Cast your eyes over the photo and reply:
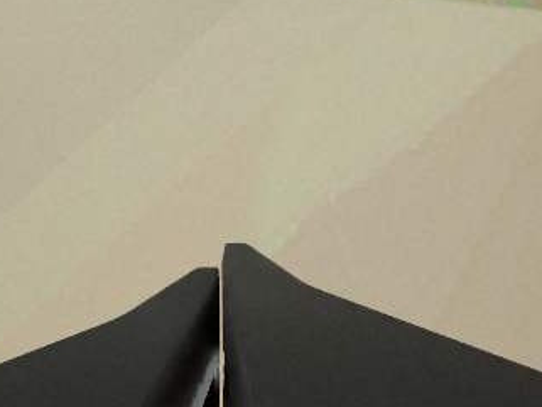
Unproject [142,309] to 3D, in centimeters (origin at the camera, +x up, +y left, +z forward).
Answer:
(-1.0, 1.2, 9.1)

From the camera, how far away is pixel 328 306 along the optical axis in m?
0.076

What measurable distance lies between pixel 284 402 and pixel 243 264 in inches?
1.99

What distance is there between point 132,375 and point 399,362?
1.9cm

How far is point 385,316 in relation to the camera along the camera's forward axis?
0.238 feet

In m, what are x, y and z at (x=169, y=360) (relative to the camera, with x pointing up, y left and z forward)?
(-0.011, 0.007, 0.072)

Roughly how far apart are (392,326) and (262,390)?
0.062ft

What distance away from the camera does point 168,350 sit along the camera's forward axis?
0.075 metres

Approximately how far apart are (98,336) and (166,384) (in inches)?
0.53

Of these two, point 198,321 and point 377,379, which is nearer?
point 377,379

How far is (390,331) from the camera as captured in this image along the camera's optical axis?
0.067 meters

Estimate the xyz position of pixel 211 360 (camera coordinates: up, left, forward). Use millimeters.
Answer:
(-16, 6, 103)

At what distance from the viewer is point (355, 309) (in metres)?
0.075

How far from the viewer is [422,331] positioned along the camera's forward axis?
67 mm

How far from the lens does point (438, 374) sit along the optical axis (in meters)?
0.056

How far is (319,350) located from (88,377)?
1.6cm

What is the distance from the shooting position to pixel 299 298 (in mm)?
80

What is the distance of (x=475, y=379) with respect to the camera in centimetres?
5.5

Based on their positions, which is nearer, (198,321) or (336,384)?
(336,384)
